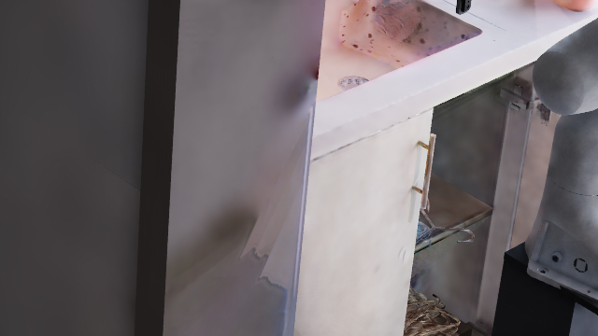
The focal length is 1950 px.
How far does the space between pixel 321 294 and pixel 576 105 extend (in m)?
0.942

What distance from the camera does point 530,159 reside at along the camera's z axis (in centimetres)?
382.7

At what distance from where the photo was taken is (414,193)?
11.788 feet

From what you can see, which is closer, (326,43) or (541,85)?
(541,85)

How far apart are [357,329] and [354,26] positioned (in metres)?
0.622

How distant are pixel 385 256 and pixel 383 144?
263 millimetres

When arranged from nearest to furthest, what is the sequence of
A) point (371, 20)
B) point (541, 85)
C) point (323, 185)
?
point (541, 85) → point (323, 185) → point (371, 20)

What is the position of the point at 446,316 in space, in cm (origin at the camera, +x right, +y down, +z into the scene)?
(30.5, 30.9, 404.2)

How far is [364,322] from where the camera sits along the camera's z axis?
3665 millimetres

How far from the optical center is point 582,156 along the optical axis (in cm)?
281.0

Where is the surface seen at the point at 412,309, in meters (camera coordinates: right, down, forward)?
(0.239, 0.298, 4.101)

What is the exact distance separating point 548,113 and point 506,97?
0.091 meters

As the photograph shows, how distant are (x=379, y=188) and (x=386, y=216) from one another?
7.7 cm

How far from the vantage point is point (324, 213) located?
3.417 metres

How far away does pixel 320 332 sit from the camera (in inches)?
140.70

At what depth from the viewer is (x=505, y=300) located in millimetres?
2996

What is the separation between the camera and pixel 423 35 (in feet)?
12.463

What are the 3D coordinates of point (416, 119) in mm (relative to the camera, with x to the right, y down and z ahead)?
(210, -88, 3491)

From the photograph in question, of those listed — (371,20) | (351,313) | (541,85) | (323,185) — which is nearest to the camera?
(541,85)

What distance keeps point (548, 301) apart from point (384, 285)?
29.89 inches

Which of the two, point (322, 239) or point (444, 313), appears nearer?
point (322, 239)

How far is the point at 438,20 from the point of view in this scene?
12.339 feet
